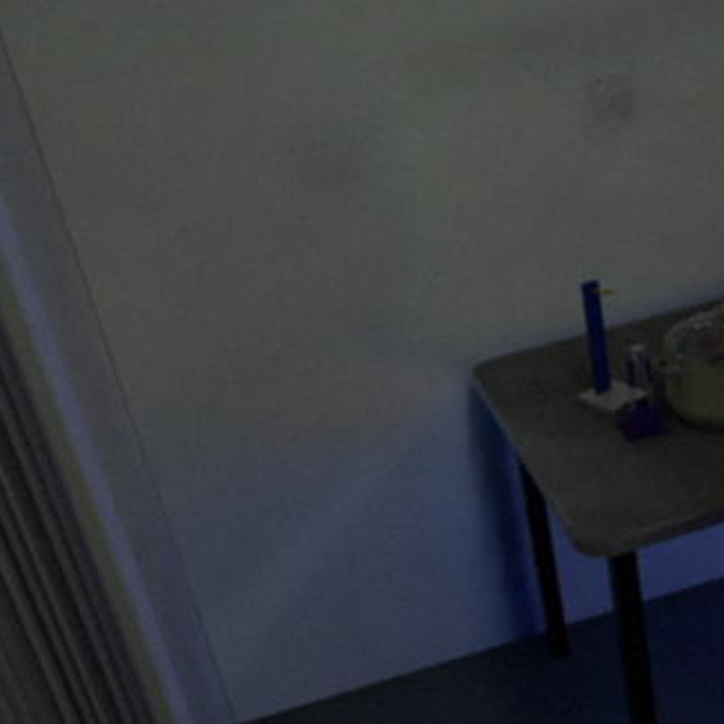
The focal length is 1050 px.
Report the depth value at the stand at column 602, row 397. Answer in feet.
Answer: 6.4
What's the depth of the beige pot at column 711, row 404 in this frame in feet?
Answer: 5.7
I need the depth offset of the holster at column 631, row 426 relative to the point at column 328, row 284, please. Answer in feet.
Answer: -1.1
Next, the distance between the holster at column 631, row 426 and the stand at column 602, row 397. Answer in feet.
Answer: 0.5
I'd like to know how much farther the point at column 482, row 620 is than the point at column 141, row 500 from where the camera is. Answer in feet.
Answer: 1.5
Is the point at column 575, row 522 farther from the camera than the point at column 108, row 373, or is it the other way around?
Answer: point at column 108, row 373
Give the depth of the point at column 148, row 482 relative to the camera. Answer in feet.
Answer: 7.2
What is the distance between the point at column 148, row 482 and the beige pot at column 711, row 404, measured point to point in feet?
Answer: 3.7
